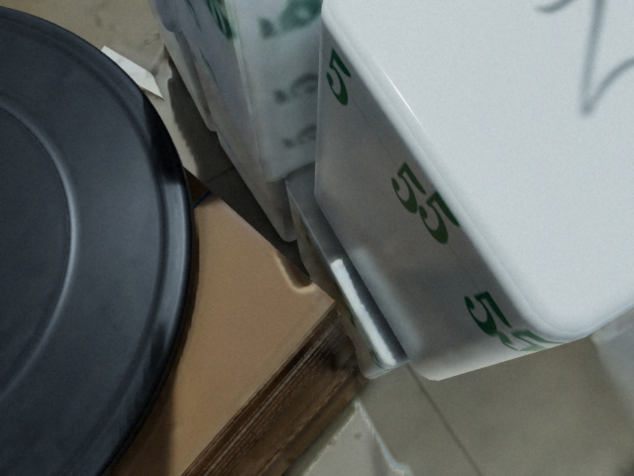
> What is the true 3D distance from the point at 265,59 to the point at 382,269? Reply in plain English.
Estimated: 11.5 centimetres.
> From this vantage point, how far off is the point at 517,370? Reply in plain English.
That's 48.3 centimetres.
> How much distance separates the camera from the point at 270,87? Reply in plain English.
Roughly 25.2 centimetres from the viewpoint.
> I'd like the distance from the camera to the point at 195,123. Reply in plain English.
56.1 centimetres from the camera.
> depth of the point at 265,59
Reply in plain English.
Maybe 23.2 centimetres.
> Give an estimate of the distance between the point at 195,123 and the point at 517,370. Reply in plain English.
Best guess: 40.6 centimetres.
